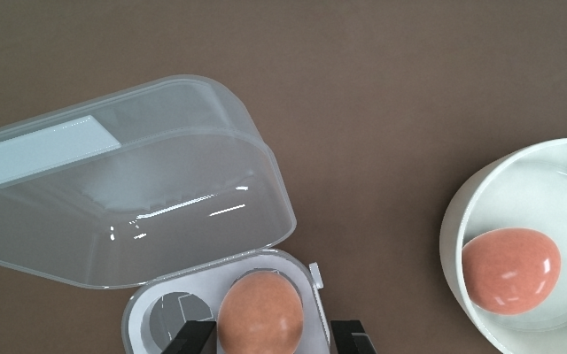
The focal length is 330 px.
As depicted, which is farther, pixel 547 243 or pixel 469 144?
pixel 469 144

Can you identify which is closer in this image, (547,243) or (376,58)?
(547,243)

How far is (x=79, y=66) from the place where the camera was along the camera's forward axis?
0.683 ft

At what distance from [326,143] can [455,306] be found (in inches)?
4.99

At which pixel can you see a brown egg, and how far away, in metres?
(250, 319), 0.138 metres

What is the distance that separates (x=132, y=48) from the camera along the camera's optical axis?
0.681 feet

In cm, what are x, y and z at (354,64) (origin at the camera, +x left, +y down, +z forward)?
(-4.4, -7.0, 20.5)

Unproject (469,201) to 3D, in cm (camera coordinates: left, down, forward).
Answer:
(-9.2, 1.2, 16.4)

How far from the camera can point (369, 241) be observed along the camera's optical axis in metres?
0.203

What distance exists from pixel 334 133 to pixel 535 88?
126 mm

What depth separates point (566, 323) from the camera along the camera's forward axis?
0.635 feet

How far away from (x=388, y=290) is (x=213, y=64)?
177mm

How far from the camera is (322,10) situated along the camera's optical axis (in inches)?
8.10

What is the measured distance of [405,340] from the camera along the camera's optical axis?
0.661 ft

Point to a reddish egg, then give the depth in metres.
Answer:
(527, 261), 0.159 metres

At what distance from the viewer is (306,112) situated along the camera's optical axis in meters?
0.205

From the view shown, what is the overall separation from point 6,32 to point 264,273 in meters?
0.222

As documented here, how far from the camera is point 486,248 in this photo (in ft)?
0.556

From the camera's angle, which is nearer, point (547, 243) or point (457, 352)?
point (547, 243)
